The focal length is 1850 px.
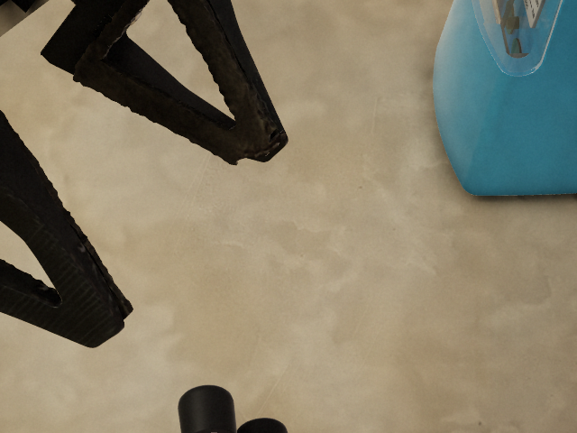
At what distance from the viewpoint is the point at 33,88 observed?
799mm

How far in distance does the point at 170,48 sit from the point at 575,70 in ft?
0.626

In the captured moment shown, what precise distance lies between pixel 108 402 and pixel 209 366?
4.1 centimetres

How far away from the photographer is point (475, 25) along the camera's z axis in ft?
2.437

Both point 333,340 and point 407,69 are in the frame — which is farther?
point 407,69

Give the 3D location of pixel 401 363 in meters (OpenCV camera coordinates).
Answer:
(0.044, 0.056, 0.712)

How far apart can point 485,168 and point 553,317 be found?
6.9cm

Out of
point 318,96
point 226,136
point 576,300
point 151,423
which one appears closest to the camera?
point 226,136

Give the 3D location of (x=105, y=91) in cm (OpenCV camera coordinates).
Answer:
(-5.6, -3.8, 56.1)

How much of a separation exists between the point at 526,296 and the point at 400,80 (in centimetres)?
12.6

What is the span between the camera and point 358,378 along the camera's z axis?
2.318 feet

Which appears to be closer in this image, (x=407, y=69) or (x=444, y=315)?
(x=444, y=315)

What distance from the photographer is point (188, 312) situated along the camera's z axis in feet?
2.375

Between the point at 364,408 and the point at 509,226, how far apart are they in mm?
110

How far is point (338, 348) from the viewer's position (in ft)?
2.347

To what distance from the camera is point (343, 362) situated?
0.711 meters

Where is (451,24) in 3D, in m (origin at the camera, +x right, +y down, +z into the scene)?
(0.069, -0.081, 0.783)

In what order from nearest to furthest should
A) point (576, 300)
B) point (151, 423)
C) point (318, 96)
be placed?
1. point (151, 423)
2. point (576, 300)
3. point (318, 96)

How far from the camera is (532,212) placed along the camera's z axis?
2.507 ft

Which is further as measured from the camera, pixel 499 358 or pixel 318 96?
pixel 318 96

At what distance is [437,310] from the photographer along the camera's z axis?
0.729 meters

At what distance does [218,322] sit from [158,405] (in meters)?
0.045

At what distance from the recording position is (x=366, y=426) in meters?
0.693
